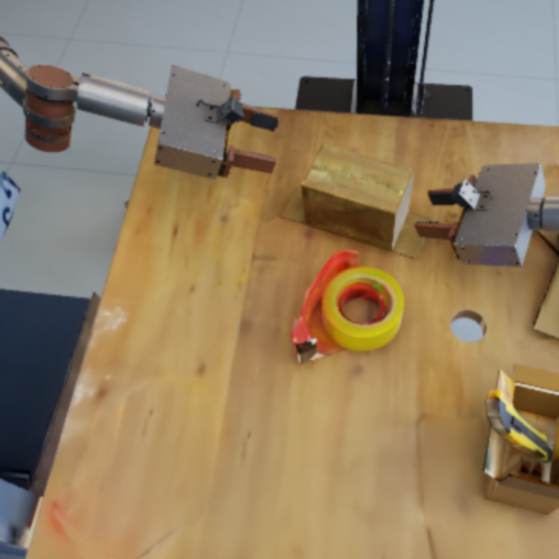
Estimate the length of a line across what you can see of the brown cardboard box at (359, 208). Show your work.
True size ≈ 12.4 cm
Edge pixels: (350, 238), (376, 158)
Size in the image = sqrt((376 - 350)^2 + (238 - 158)^2) = 84 px
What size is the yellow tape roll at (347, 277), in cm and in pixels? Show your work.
True size ≈ 12.1 cm
Edge pixels: (363, 266), (363, 350)
Size in the image = 350 - 266 = 84 px
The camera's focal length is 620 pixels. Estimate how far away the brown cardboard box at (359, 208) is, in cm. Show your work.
Distance from the camera = focal length * true size / size in the image = 620 * 12.4 / 84 = 91.5 cm
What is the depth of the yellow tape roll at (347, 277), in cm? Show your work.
Distance from the camera = focal length * true size / size in the image = 620 * 12.1 / 84 = 89.3 cm
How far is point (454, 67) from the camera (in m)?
2.24
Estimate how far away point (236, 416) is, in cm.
82.9
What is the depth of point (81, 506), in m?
0.78
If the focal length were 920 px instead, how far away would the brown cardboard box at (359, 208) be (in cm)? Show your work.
Distance from the camera = focal length * true size / size in the image = 920 * 12.4 / 84 = 135.8 cm
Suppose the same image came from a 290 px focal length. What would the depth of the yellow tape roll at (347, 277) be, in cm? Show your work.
Distance from the camera = focal length * true size / size in the image = 290 * 12.1 / 84 = 41.8 cm
